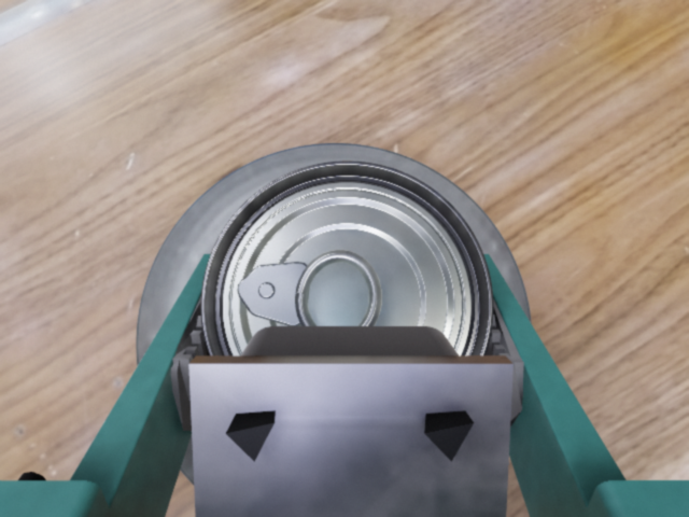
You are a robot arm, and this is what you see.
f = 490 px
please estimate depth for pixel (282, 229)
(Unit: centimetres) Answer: 12.0 cm
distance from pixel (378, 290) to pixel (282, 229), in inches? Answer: 1.1 in
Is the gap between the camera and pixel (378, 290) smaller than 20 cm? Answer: Yes
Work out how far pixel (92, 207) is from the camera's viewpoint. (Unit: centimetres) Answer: 23.5 cm
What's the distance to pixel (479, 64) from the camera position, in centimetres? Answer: 25.1 cm
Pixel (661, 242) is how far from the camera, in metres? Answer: 0.229 m
